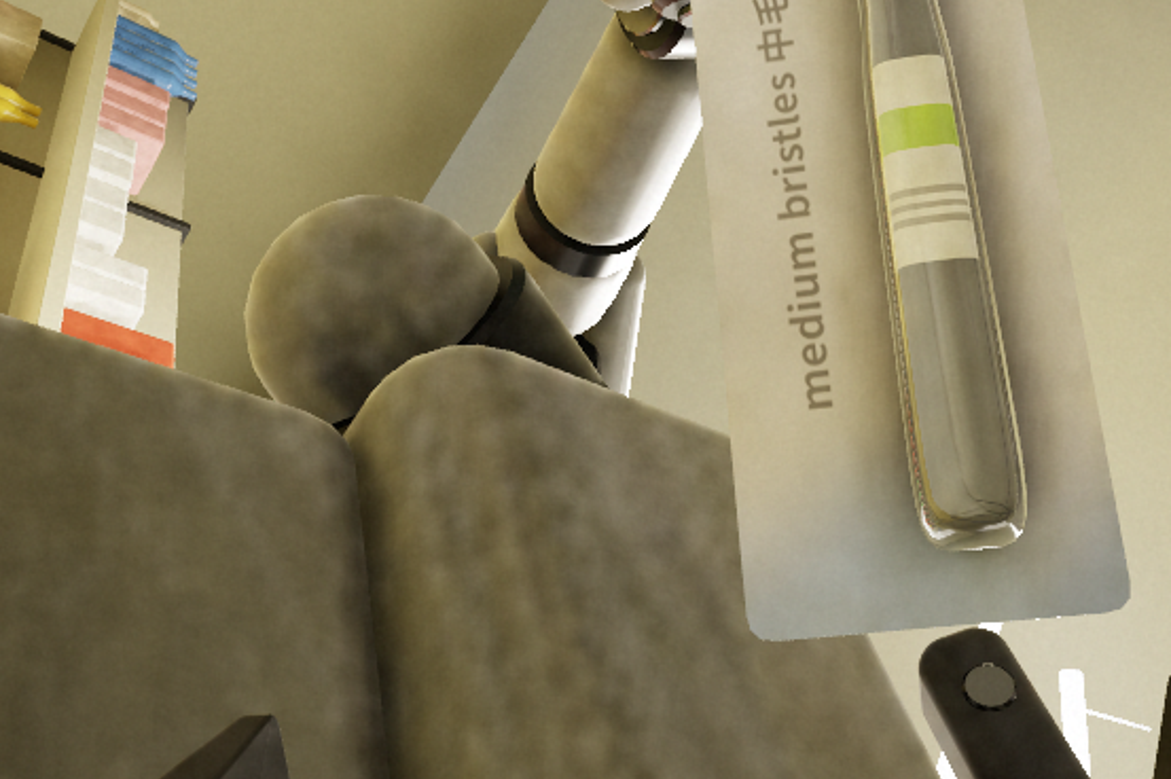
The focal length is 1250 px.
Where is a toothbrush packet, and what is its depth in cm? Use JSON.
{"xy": [858, 47], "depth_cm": 20.9}
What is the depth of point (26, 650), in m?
0.197
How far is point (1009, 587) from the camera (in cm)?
18.0
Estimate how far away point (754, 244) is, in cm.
20.2
